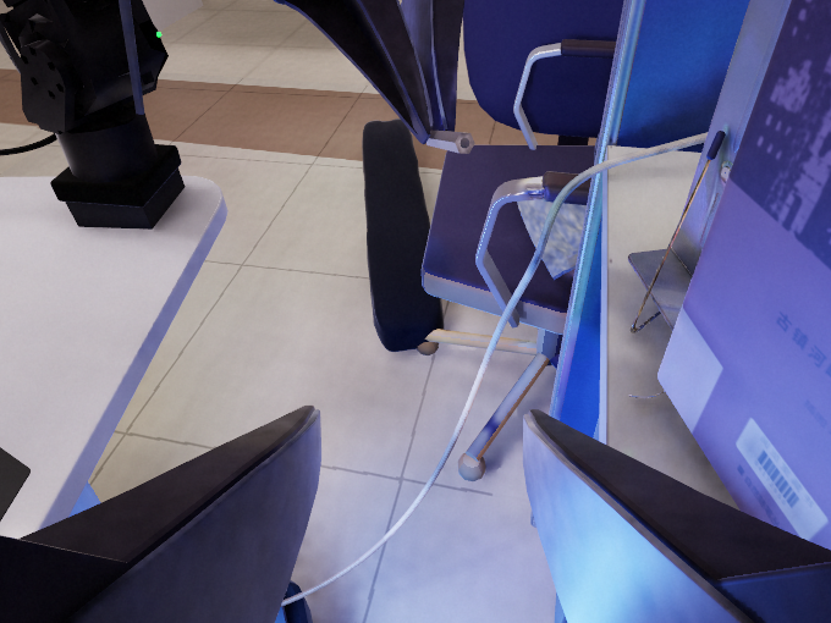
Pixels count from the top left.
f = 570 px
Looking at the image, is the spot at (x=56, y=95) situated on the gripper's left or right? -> Left
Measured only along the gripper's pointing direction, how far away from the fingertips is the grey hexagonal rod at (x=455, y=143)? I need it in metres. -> 0.053 m
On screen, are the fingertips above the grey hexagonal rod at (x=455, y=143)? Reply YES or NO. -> NO
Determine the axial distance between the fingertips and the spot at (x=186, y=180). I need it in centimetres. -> 39.5 cm
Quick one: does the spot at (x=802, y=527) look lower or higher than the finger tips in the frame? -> Lower
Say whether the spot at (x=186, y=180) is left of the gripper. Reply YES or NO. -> YES
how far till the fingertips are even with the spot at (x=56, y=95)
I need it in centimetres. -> 27.1 cm
